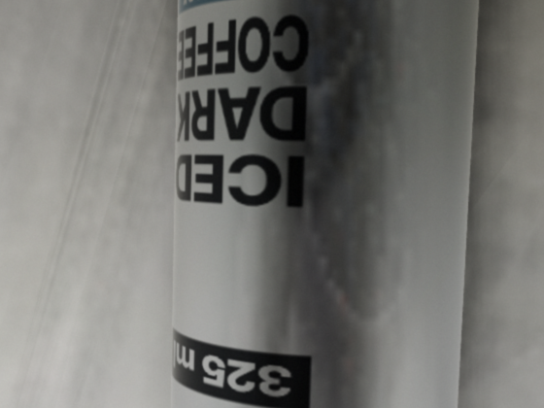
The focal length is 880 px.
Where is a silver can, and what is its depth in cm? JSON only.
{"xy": [359, 41], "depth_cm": 14.1}
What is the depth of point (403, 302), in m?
0.148
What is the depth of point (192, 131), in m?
0.156
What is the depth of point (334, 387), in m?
0.147
